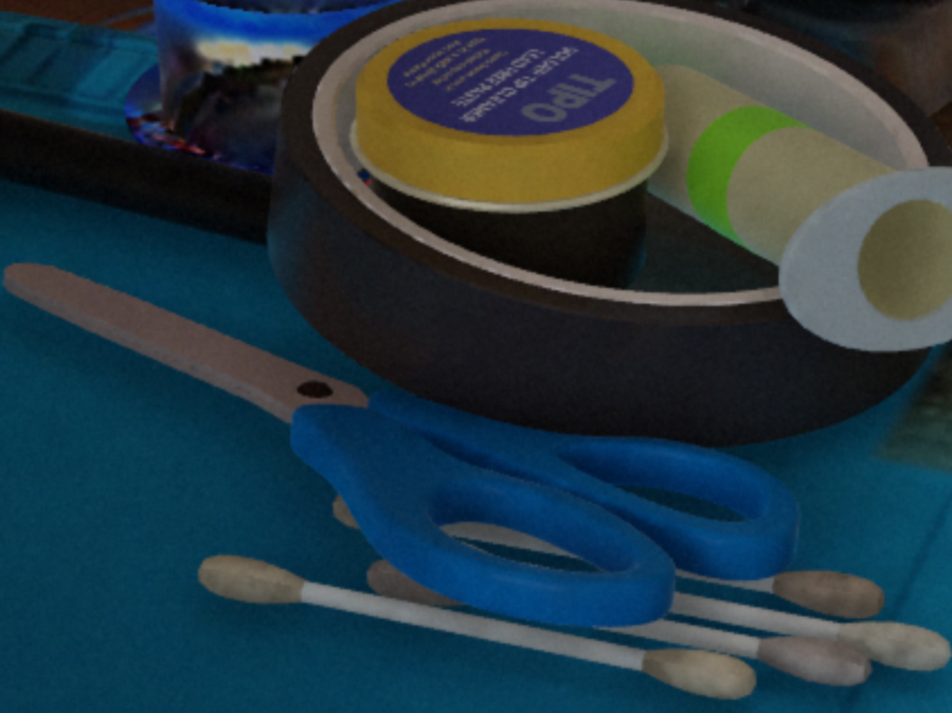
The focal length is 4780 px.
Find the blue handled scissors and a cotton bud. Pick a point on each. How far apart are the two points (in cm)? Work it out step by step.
Blue handled scissors: pixel (473, 471), depth ≈ 59.6 cm
Cotton bud: pixel (674, 662), depth ≈ 57.2 cm
Offset across the image ≈ 3.3 cm
Depth offset = 59.6 − 57.2 = 2.4 cm
Distance = √(offset across the image² + depth offset²) = √(3.3² + 2.4²) = 4.1 cm
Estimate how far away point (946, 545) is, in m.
0.61
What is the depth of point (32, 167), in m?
0.68
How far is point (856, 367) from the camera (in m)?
0.63
